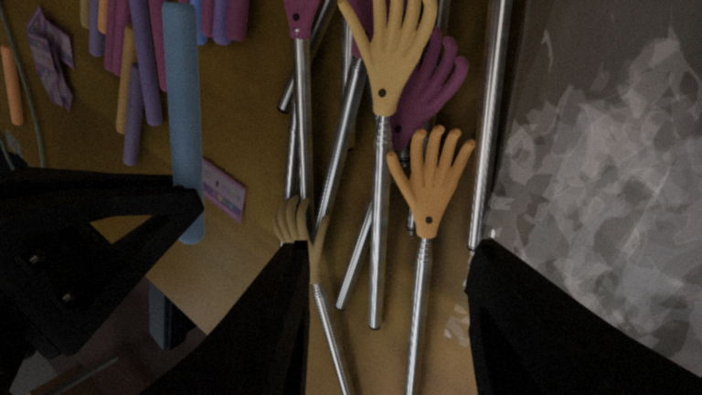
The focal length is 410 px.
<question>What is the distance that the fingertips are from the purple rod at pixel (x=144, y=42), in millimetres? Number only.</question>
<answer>331</answer>
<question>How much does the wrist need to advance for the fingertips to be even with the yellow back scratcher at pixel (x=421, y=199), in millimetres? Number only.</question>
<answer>108</answer>
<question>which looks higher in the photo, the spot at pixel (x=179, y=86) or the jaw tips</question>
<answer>The spot at pixel (x=179, y=86).</answer>
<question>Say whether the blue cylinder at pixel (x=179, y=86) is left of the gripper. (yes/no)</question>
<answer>Yes.</answer>
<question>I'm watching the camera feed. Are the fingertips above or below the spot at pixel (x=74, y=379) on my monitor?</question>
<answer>Above.</answer>
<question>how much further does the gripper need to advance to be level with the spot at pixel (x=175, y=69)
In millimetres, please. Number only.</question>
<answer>101</answer>
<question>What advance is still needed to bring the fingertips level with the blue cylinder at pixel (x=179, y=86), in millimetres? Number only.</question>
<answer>100</answer>
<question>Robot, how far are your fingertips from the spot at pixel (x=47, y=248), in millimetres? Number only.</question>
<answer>154</answer>
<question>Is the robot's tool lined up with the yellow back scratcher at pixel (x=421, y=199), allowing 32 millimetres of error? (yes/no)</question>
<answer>No.</answer>
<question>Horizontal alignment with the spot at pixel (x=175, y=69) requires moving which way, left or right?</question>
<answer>left</answer>
